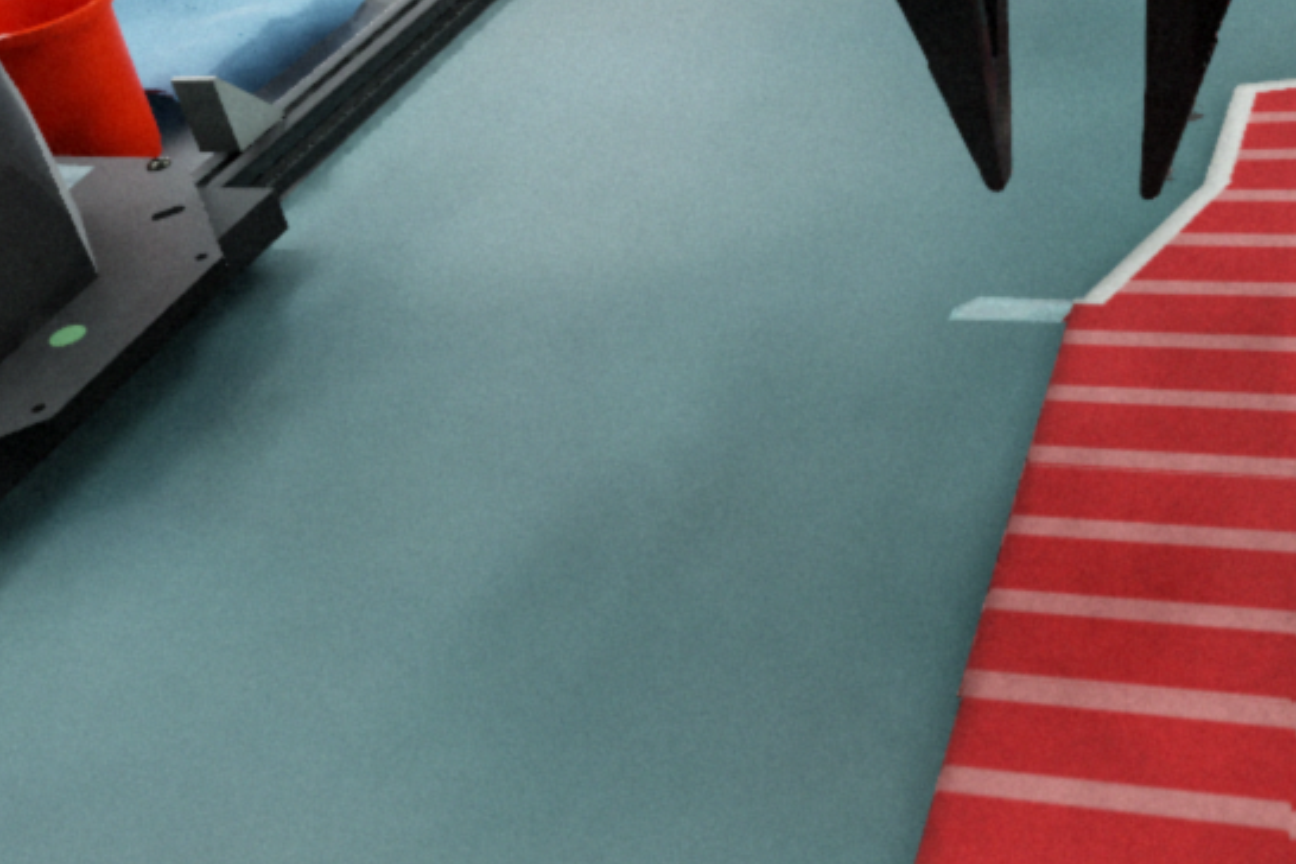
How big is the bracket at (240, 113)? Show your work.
True size ≈ 3.7 cm
Opposite edges: (183, 113), (284, 113)
Apparent size = 284 - 183 = 101 px
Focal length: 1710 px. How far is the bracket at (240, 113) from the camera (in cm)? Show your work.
Depth = focal length * true size / apparent size = 1710 * 3.7 / 101 = 62.6 cm
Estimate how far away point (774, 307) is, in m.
0.513
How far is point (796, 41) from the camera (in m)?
0.673
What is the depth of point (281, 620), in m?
0.427
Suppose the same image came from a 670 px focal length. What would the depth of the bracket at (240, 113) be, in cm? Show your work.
Depth = focal length * true size / apparent size = 670 * 3.7 / 101 = 24.5 cm
